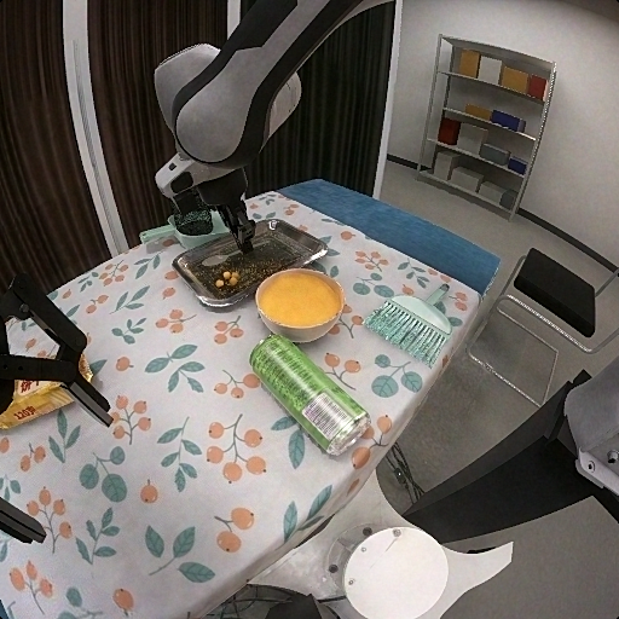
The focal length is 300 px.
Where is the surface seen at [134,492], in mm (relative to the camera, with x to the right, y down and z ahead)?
(-184, 193, 238)

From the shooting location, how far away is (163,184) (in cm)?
33.5

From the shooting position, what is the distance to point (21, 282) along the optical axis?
0.105 metres

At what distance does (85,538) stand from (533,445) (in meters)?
0.570

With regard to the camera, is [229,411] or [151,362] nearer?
[229,411]

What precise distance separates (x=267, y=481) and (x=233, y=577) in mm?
108

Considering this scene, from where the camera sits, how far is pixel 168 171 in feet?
1.135

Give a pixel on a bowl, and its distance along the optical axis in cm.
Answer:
(301, 298), 41.2 cm

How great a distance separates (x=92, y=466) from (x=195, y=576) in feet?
0.557

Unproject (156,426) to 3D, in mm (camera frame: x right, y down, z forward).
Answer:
(-177, 135, 299)

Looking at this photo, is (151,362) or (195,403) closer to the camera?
(195,403)

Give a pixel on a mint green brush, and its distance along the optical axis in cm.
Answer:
[433, 316], 44.0 cm

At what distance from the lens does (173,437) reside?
0.958 feet

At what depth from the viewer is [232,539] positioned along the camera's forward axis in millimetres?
218

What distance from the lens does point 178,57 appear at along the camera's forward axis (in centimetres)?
22.6

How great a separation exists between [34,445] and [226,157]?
0.421 m

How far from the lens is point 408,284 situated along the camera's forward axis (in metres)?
0.510

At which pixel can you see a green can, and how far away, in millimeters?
[323, 420], 269 millimeters

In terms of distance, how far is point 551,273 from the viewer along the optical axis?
1.036 metres

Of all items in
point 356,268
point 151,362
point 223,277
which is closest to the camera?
point 151,362
